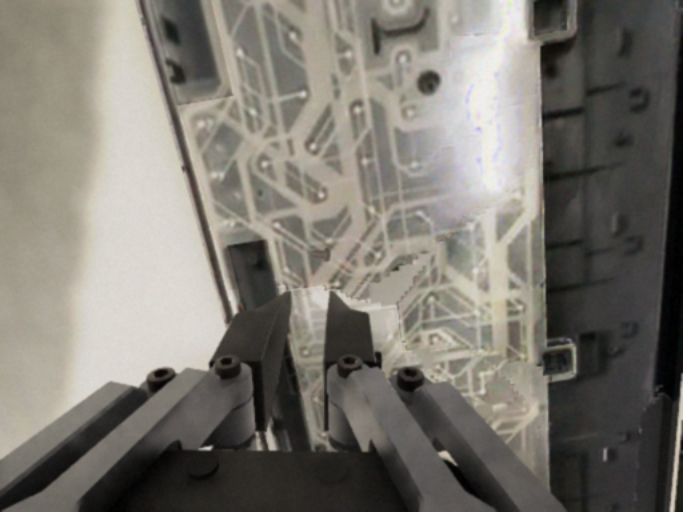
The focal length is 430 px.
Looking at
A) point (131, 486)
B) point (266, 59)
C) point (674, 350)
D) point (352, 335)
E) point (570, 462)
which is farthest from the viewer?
point (570, 462)

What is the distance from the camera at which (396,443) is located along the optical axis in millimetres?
64

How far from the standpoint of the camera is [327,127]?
0.16 meters

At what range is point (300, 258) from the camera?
17.8cm

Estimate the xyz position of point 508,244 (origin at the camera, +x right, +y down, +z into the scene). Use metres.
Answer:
(0.069, -0.005, 0.176)

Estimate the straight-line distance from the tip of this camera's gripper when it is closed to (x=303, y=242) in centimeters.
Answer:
2.6

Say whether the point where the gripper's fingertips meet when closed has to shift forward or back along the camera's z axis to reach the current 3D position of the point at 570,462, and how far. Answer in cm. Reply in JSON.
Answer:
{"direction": "forward", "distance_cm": 5.5}

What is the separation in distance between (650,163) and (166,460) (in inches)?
7.69

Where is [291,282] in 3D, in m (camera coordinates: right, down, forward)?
(-0.021, 0.011, 0.181)

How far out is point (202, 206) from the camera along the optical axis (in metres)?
0.17

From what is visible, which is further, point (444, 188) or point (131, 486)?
point (444, 188)

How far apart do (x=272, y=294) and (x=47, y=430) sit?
0.403ft

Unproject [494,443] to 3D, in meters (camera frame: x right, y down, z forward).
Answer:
(0.023, 0.028, 0.064)

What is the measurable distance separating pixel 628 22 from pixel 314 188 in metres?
0.13

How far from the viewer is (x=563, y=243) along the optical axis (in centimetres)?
18.1

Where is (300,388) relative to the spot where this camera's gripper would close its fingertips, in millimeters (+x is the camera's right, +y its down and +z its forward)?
(-7, 46, 36)

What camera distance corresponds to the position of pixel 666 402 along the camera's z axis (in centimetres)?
20.3

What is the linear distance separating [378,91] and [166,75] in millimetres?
78

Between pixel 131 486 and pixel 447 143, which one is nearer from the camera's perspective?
pixel 131 486

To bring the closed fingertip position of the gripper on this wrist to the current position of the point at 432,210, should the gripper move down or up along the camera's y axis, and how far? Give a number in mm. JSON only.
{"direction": "up", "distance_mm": 34}

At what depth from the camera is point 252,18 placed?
0.15m

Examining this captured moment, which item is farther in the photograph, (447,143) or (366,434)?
(447,143)

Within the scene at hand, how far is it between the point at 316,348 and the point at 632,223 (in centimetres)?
14.4

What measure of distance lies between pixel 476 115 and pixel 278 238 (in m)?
0.09

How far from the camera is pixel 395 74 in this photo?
0.16 metres

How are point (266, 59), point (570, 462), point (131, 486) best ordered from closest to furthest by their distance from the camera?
1. point (131, 486)
2. point (266, 59)
3. point (570, 462)

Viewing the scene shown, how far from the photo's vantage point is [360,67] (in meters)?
0.16
